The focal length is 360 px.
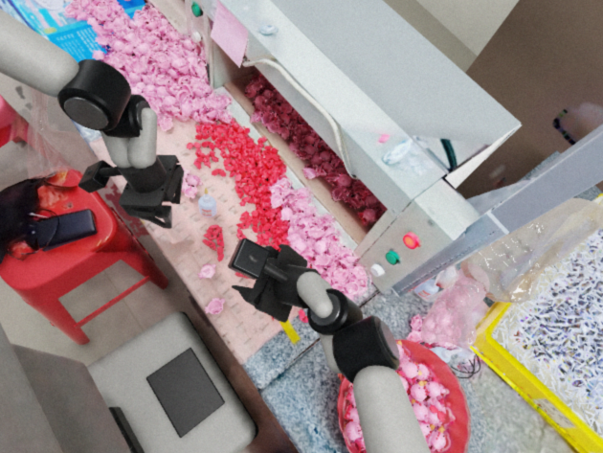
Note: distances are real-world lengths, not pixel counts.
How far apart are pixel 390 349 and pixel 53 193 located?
1000mm

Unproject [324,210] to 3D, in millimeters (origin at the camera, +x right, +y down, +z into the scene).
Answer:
(55, -38, 833)

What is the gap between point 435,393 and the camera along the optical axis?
2.179ft

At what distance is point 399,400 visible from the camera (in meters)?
0.35

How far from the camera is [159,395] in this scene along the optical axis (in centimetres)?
105.0

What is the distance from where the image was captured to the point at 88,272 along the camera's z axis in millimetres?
976

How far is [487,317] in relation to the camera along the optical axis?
794mm

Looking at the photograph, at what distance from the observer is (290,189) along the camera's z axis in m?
0.81

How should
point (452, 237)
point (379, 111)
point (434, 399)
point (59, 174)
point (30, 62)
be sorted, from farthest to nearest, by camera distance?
point (59, 174), point (434, 399), point (379, 111), point (452, 237), point (30, 62)

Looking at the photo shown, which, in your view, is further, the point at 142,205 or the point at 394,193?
the point at 394,193

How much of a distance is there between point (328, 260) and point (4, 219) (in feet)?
2.68

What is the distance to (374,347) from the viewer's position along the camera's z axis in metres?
0.38

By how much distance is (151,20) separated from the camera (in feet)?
3.15

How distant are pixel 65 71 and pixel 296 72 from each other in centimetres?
35.4

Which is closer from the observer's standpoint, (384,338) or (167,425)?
(384,338)

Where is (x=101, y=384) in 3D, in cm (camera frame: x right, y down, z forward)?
(-58.1, 46.0, 104.1)

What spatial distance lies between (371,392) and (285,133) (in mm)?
663

